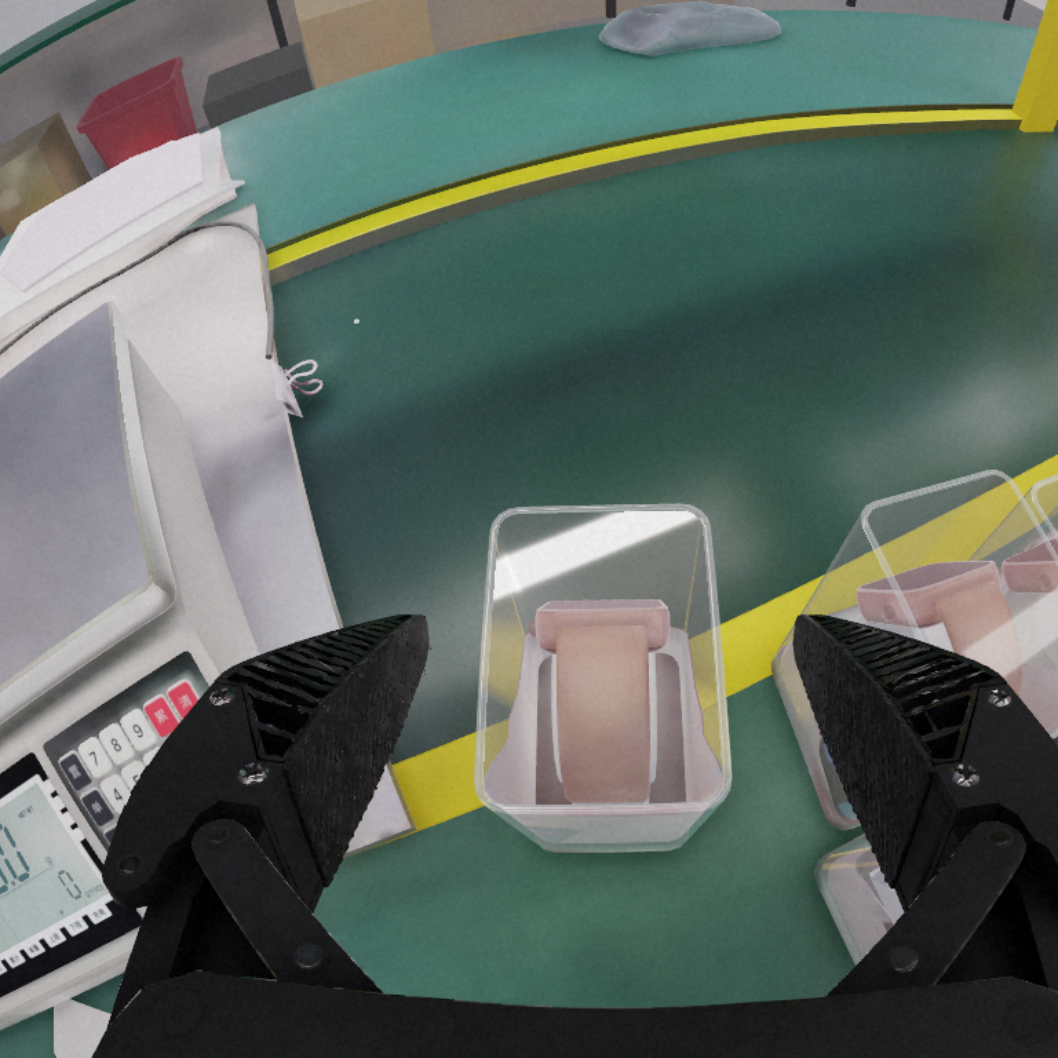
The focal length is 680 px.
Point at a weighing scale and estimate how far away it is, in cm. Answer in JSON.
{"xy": [37, 547], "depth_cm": 21.7}
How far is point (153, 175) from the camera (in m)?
0.563
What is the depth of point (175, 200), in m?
0.530
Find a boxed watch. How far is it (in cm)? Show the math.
Pixel: (652, 750)
Endpoints: (479, 678), (724, 678)
Apparent size = 724 - 479 = 245 px
Real size: about 6.3 cm
Depth = focal length * real size / apparent size = 680 * 6.3 / 245 = 17.5 cm
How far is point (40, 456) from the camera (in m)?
0.244
